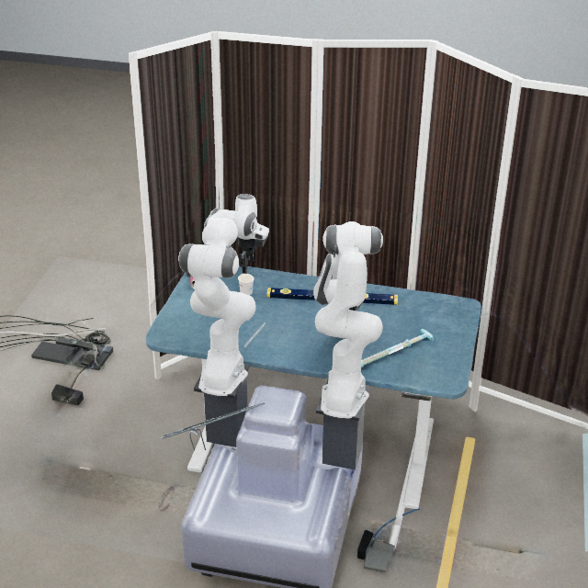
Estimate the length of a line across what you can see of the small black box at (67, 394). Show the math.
Actual span ≈ 16.3 cm
Edge pixels: (51, 391), (83, 398)
Span in the image = sqrt((83 - 51)^2 + (398 - 391)^2) = 33 px
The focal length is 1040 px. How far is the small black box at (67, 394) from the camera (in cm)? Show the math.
Distance from the camera = focal length * actual span / span in the image = 1040 * 16.3 / 33 = 513.7 cm
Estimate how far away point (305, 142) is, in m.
4.776
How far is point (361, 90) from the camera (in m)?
4.624
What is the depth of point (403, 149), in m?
4.794
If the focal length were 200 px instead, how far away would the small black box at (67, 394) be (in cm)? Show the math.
Distance from the camera = focal length * actual span / span in the image = 200 * 16.3 / 33 = 98.8 cm
